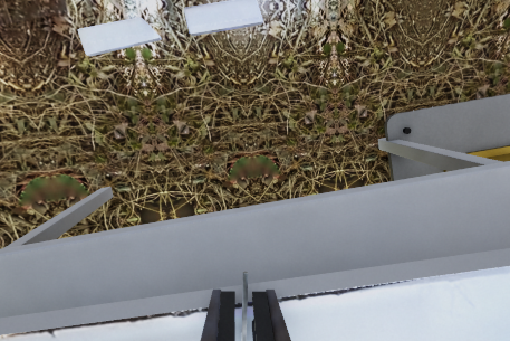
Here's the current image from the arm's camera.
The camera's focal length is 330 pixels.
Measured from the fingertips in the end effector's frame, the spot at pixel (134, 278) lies 4.6 inches to the left, 3.1 inches down and 7.2 inches forward.
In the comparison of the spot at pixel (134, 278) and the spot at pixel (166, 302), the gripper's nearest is the spot at pixel (166, 302).
